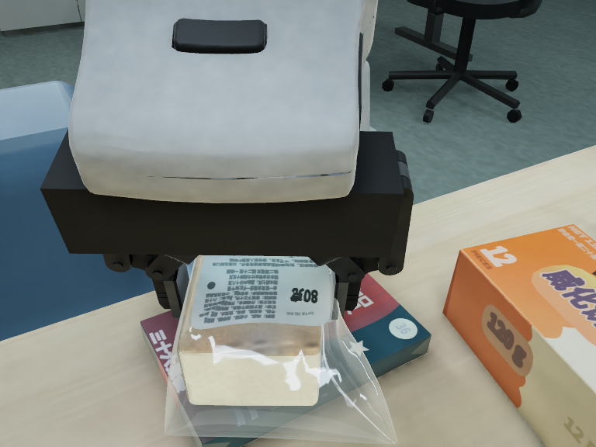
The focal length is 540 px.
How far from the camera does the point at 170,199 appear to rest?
0.408ft

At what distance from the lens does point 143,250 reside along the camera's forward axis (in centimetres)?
15.1

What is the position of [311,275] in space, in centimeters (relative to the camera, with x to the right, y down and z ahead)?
(0.7, 2.7, 28.1)

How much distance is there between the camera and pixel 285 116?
116 millimetres

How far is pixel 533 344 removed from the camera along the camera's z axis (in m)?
0.273

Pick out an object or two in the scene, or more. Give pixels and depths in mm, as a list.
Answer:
- bread [232,352]: 248 mm

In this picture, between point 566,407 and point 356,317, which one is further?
point 356,317

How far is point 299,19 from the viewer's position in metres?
0.128

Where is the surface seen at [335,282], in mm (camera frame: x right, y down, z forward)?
(19, 30, 274)

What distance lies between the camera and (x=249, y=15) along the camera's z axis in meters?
0.128

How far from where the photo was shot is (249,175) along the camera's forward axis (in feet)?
0.383

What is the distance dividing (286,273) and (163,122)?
175mm

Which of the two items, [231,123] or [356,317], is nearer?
[231,123]

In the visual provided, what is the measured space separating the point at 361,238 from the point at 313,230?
13 mm

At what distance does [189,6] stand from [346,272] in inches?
6.44

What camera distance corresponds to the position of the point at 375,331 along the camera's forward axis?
1.045 ft

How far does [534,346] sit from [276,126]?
216mm

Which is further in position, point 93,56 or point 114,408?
point 114,408
